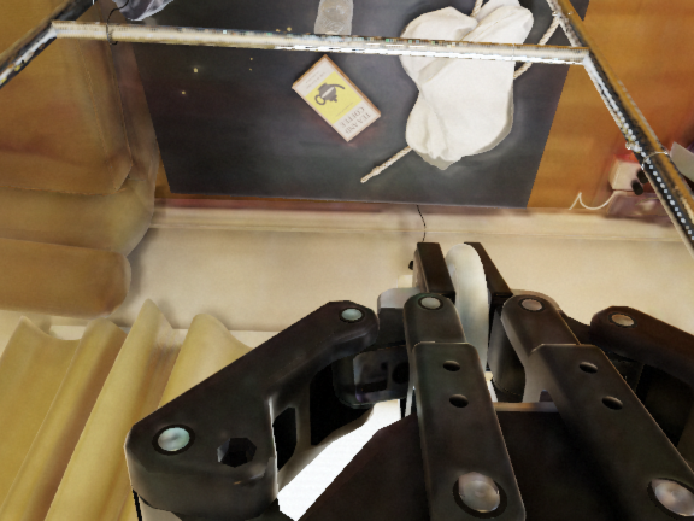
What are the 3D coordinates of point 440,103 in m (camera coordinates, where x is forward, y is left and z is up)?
(1.124, -0.193, 0.325)

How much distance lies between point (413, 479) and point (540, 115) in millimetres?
1234

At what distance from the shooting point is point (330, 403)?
0.414ft

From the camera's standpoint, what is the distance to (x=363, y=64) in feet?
3.719

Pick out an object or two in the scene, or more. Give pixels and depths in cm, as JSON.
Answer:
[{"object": "yellow rectangular block", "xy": [335, 97], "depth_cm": 116.8}]

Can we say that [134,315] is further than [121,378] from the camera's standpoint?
Yes

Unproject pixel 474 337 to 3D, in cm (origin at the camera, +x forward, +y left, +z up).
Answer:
(12.7, -3.0, -1.8)

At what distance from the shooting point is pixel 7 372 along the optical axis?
49.86 inches

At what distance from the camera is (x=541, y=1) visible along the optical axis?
40.53 inches

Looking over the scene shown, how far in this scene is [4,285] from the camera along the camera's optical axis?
128.2 cm

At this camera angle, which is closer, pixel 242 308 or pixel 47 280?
pixel 47 280

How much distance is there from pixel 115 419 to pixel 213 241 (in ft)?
2.755

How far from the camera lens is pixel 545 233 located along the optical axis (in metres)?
1.819

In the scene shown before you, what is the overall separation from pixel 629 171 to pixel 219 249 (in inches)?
53.13

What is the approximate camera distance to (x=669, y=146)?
1729mm

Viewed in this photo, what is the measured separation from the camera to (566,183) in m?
1.848

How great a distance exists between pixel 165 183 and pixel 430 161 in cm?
109.9

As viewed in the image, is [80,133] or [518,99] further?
[80,133]
